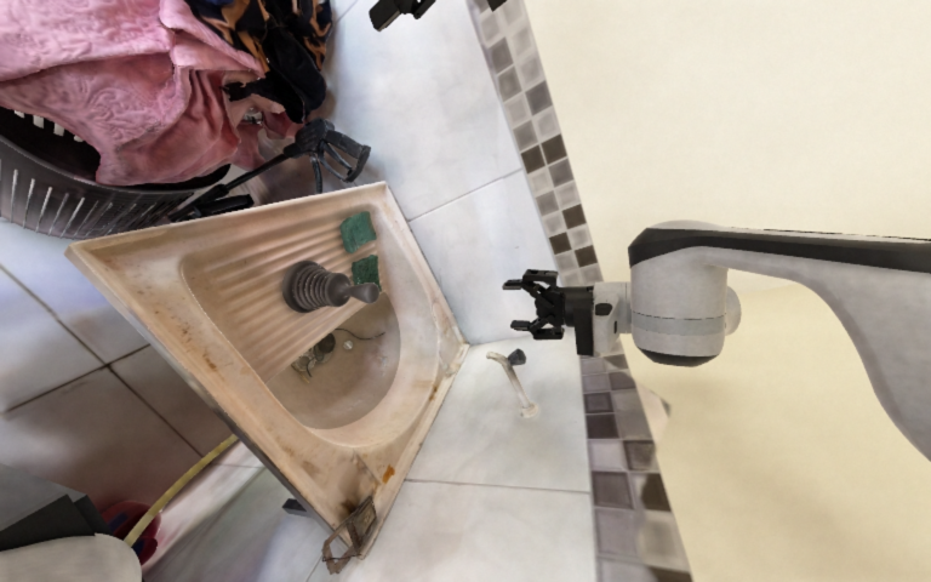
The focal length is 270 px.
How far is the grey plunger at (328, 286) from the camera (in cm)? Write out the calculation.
Physical size: about 18.4 cm
Edges: (282, 286), (377, 286)
Size in pixels = 377 - 282 = 95 px
Distance = focal length * physical size / size in pixels = 270 * 18.4 / 95 = 52.3 cm
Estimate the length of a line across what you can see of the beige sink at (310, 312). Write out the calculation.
Physical size: about 59.4 cm
Edges: (209, 408), (405, 222)
Size in pixels = sqrt((405 - 209)^2 + (408 - 222)^2) = 270 px
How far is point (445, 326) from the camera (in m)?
0.87
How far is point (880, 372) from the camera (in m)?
0.16
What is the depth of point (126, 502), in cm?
76.2
